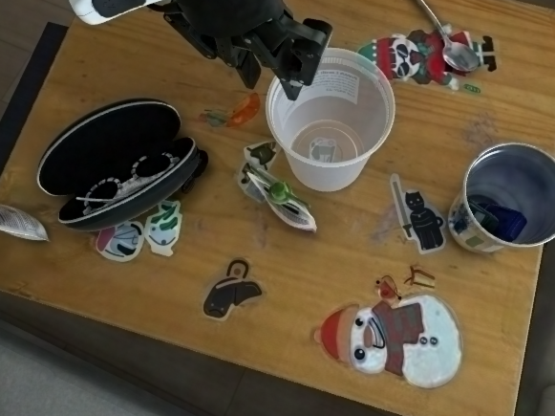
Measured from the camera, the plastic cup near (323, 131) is 24.8 inches away.
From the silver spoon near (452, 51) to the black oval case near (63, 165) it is 18.5 inches.
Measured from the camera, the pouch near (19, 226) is 22.4 inches away.
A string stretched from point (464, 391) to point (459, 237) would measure 6.1 inches.
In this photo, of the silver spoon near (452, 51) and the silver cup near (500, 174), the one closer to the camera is the silver cup.
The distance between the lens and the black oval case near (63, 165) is 24.4 inches.
